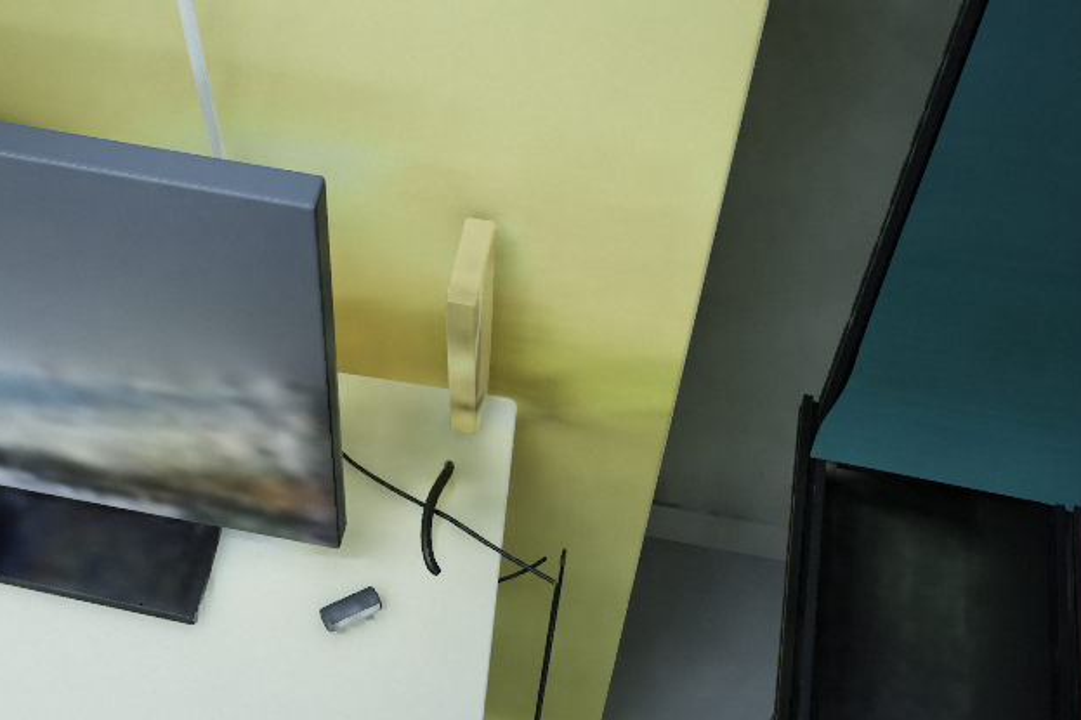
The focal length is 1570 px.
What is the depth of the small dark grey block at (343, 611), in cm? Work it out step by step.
Real size ≈ 4.1 cm
Edge pixels: (323, 621), (377, 596)
Size in the image = √((377 - 323)² + (621 - 596)²) = 60 px
Distance = focal length · real size / size in the image = 1570 · 4.1 / 60 = 107.3 cm
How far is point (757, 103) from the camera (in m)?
1.379
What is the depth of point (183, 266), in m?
0.837
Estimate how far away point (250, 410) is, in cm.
93.5
